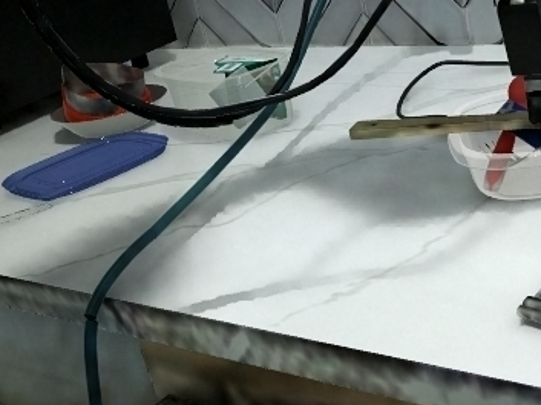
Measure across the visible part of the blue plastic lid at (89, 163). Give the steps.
Actual size ≈ 16.7 cm
Endpoints: (13, 194), (162, 135)
Apparent size = √((162 - 13)² + (194 - 135)²) = 160 px
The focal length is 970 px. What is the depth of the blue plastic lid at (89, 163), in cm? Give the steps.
Depth = focal length × actual size / apparent size = 970 × 16.7 / 160 = 101.2 cm
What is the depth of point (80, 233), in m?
0.822
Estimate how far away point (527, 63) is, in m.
0.669
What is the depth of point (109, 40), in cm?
127.4
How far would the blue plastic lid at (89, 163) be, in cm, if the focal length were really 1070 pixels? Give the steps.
Depth = focal length × actual size / apparent size = 1070 × 16.7 / 160 = 111.7 cm
